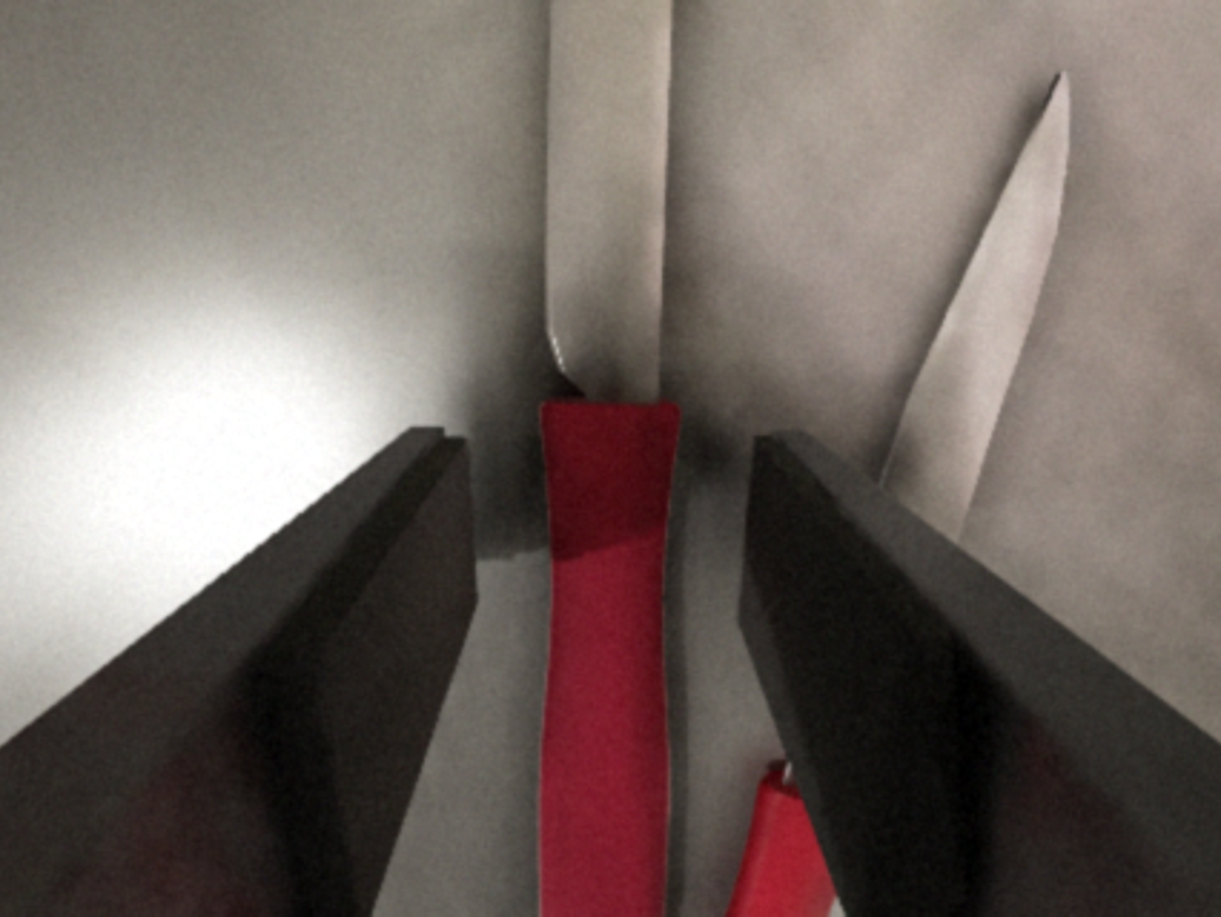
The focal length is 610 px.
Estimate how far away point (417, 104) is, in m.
0.07
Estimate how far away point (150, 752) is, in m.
0.03
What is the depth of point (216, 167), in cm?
7.4
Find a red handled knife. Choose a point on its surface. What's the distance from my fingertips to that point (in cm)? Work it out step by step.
Where the fingertips would meet: at (606, 525), depth ≈ 7.5 cm
Red handled knife: at (609, 491), depth ≈ 7.7 cm
Ahead = object depth − fingertip depth = 7.7 − 7.5 = 0.2 cm
Right of the fingertips ≈ 0.0 cm
Down from the fingertips ≈ -0.4 cm
Total distance = √(ahead² + right² + down²) = √(0.2² + 0.0² + (-0.4)²) = 0.4 cm
